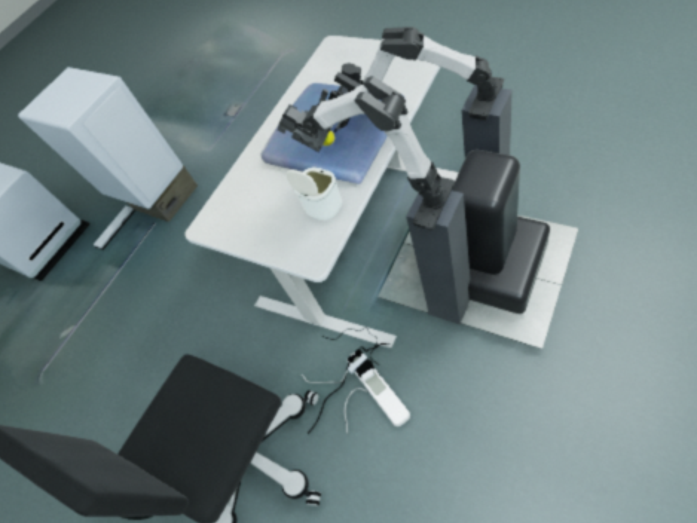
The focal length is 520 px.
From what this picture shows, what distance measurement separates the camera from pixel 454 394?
206.4cm

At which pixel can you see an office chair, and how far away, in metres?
(187, 477), 1.650 metres

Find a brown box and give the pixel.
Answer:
(161, 211)

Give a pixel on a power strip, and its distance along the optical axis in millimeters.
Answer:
[367, 379], 2144 millimeters

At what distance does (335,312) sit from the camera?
2.39 m

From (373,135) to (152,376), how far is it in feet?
4.95

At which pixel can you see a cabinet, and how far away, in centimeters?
(86, 115), 232.7 centimeters

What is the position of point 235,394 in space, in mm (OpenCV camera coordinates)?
(-377, 445, 1764)

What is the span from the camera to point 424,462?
1.96 metres

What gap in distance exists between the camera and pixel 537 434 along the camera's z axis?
191.4 cm

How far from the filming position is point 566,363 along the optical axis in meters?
2.02

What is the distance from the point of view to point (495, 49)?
10.199ft

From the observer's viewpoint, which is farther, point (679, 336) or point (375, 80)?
point (679, 336)

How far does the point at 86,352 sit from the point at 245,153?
1342 millimetres

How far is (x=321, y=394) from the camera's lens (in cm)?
219.4

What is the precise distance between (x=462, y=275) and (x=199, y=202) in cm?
168.3

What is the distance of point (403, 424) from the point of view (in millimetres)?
2049

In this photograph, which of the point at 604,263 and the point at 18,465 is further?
the point at 604,263

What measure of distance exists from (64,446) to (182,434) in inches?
15.59

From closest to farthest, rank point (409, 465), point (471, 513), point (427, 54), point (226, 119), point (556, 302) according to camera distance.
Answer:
point (427, 54)
point (471, 513)
point (409, 465)
point (556, 302)
point (226, 119)

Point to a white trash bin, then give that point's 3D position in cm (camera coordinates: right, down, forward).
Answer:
(317, 180), at (-10.8, -28.2, 180.1)

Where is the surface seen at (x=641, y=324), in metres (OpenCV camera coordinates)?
(1.161, 0.250, 2.035)
